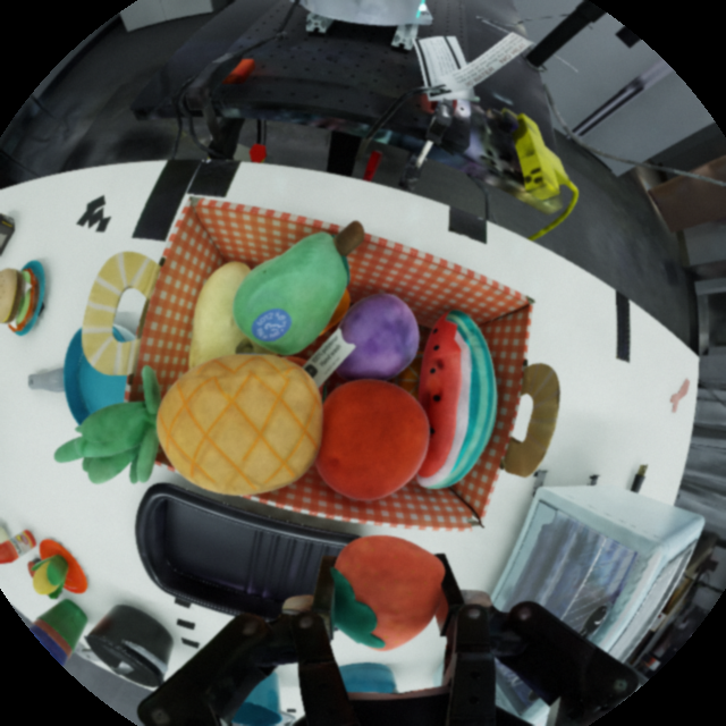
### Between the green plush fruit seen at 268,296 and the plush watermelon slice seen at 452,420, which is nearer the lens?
The green plush fruit

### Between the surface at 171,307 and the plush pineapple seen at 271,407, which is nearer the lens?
The plush pineapple seen at 271,407

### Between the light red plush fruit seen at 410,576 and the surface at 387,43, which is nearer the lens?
The light red plush fruit seen at 410,576

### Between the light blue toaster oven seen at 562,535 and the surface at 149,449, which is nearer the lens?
The surface at 149,449

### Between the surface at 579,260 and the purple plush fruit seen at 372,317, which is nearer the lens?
The purple plush fruit seen at 372,317

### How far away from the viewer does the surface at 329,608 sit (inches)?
3.2 inches

